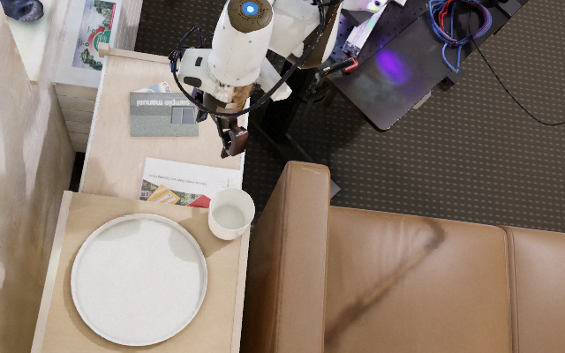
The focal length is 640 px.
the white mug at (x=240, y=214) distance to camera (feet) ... 4.5
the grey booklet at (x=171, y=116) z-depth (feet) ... 4.8
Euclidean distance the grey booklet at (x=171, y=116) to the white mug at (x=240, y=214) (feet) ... 0.9
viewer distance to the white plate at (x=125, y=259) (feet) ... 4.3
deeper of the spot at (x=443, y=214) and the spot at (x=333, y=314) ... spot at (x=443, y=214)
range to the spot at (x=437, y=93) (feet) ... 8.1
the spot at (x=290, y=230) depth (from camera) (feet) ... 4.7
